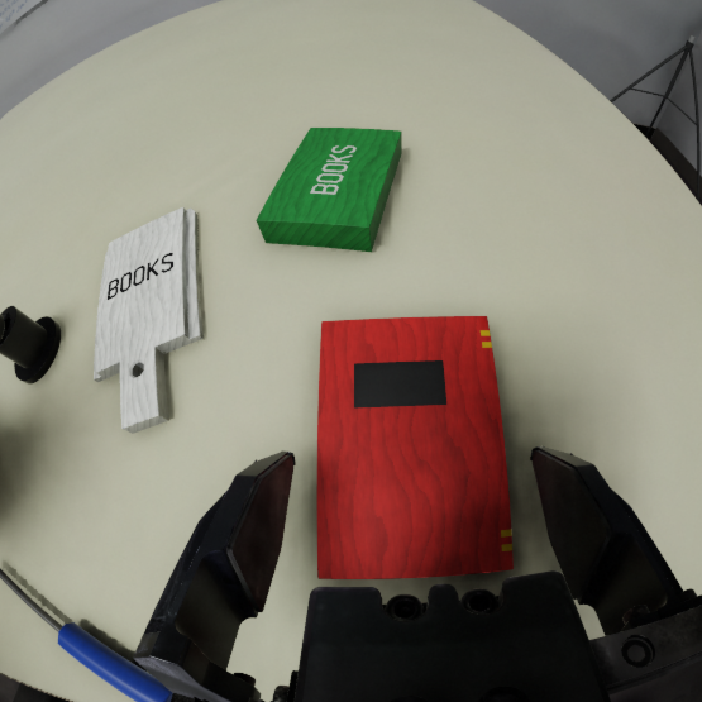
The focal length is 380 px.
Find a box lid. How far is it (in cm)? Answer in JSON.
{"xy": [320, 175], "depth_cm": 17.5}
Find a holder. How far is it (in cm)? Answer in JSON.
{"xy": [34, 352], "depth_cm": 15.7}
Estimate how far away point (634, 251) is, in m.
0.18
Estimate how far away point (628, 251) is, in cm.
17.8
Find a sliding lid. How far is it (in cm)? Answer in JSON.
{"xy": [135, 310], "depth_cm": 16.3}
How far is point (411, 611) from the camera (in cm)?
4.8
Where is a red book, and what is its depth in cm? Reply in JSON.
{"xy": [378, 487], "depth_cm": 12.6}
